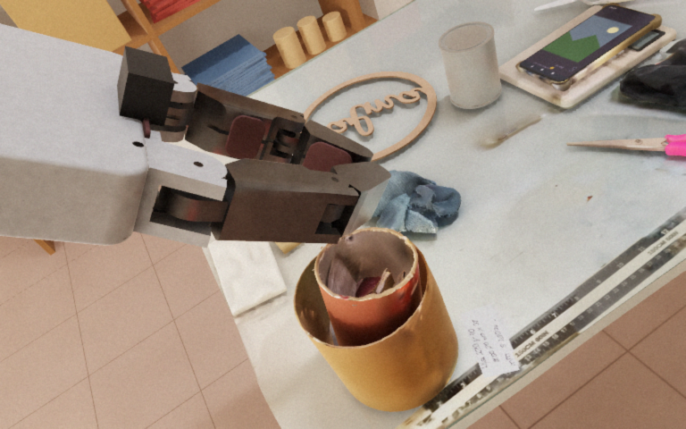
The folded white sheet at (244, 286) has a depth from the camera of 0.59 metres.
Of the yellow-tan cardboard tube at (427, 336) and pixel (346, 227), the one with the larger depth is the yellow-tan cardboard tube at (427, 336).
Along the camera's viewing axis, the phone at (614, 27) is 0.67 metres out.
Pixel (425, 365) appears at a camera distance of 0.42 metres.
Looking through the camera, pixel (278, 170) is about 0.29 metres away.
